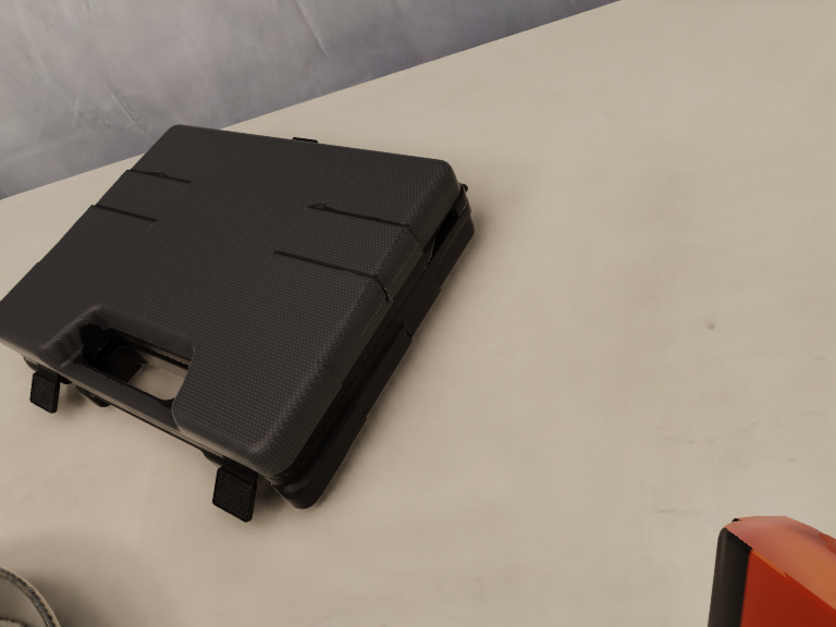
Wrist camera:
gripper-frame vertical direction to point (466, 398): down
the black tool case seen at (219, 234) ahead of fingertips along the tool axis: 35.9cm
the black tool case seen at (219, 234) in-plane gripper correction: left by 11.3cm and up by 1.0cm
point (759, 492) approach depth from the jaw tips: 20.0cm
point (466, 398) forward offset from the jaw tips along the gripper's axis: 28.2cm
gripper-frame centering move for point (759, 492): right by 15.4cm and down by 8.3cm
